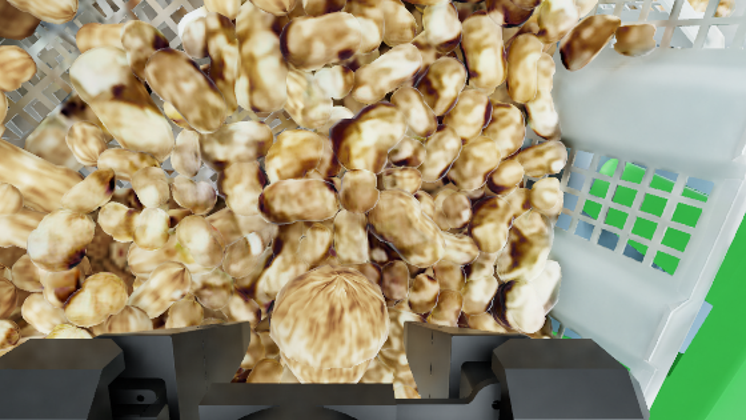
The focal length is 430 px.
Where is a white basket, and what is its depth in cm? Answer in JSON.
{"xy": [668, 116], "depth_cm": 23.6}
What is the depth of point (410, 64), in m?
0.244
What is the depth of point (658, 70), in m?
0.241
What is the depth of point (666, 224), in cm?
24.3
